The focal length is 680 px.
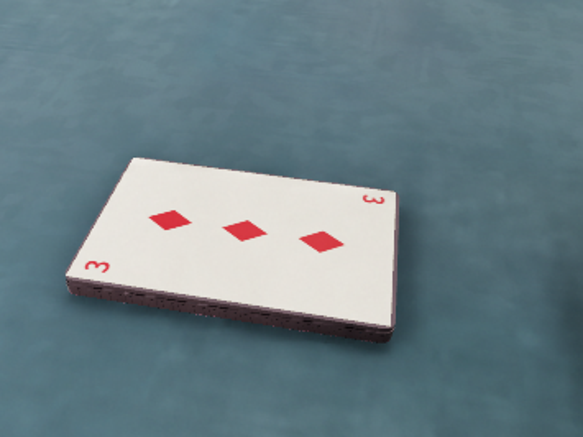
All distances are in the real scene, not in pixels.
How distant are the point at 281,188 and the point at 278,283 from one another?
0.043 meters

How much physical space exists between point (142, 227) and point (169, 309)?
0.030 m

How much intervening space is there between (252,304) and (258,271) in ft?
0.041

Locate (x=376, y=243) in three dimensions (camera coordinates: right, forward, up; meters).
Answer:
(0.025, 0.200, -0.007)

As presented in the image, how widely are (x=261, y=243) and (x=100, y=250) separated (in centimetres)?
4.6

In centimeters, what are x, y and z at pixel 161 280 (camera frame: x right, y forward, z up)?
(-3.6, 18.3, -1.7)

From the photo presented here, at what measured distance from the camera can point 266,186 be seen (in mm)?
218

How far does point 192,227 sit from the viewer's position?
0.658 feet

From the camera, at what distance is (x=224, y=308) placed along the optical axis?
18.0cm

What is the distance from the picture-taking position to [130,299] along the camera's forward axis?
0.183 metres

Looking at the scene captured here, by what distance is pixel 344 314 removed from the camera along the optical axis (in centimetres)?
17.8

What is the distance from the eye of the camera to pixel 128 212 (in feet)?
0.669

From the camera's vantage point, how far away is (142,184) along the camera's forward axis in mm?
215

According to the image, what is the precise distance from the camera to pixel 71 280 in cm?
18.1

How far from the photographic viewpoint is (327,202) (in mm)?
213

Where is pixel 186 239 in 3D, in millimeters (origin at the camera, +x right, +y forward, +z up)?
(-31, 197, -6)
